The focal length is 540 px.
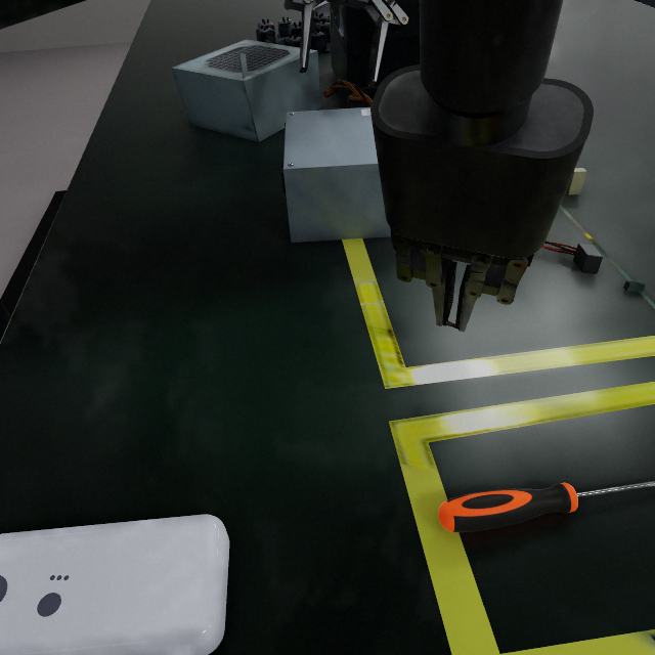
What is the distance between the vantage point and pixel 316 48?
109.8 centimetres

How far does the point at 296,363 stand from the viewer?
458 millimetres

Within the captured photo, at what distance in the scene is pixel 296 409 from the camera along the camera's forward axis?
1.382 ft

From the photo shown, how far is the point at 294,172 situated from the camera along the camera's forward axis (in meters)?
0.540

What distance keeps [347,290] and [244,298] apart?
101mm

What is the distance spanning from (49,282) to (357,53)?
1.859 ft

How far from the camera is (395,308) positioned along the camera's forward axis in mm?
506

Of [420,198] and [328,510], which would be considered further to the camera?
[328,510]

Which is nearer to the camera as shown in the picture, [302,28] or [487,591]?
[487,591]

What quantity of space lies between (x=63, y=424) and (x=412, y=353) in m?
0.284

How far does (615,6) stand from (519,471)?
1370mm

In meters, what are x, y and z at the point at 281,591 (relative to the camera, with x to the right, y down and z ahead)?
(-0.027, 0.155, 0.320)

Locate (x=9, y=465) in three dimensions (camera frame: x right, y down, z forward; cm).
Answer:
(-23.0, 10.0, 39.5)

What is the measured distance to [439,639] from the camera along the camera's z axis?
297mm

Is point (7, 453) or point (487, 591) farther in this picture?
point (7, 453)

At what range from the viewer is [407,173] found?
252 mm

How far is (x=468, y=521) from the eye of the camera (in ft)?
1.073
